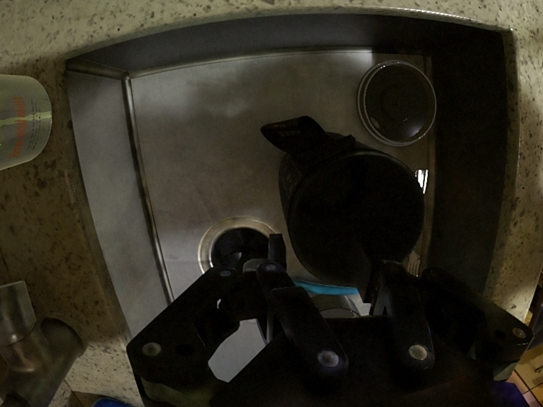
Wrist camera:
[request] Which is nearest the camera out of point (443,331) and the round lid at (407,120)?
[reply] point (443,331)
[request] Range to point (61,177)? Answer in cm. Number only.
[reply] 21.1
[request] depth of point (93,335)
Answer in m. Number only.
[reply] 0.259
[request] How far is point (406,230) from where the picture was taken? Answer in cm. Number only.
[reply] 23.4
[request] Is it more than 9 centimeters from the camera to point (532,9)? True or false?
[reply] True
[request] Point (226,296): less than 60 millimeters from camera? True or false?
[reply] False
